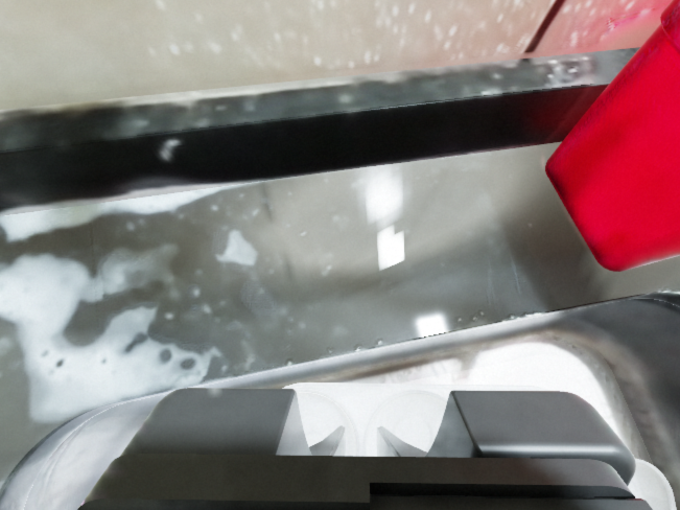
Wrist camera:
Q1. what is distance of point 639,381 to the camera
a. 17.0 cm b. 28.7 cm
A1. b. 28.7 cm

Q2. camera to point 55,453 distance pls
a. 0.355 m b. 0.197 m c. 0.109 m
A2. b. 0.197 m

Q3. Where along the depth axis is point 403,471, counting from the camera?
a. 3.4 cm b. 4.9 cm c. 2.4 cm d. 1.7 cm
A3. a. 3.4 cm

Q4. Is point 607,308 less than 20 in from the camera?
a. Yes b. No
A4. a. Yes

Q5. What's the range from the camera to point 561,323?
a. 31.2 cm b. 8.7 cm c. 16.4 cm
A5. a. 31.2 cm

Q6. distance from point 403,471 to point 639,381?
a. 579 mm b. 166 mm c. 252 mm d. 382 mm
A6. d. 382 mm

